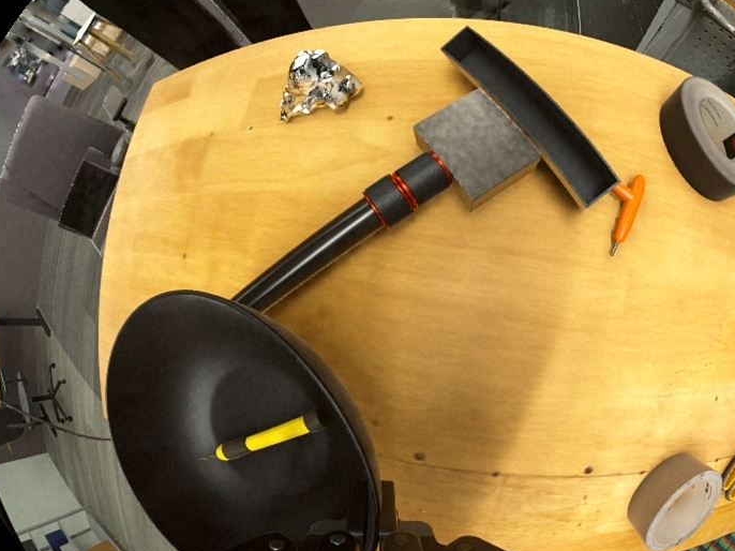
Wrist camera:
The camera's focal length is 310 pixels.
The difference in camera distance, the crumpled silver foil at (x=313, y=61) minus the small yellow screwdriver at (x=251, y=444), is 3.2 inches.
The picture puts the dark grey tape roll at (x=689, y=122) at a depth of 5.5 inches.
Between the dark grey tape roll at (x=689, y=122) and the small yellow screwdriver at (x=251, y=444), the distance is 16.6 inches.
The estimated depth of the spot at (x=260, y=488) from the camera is 6.4 inches.
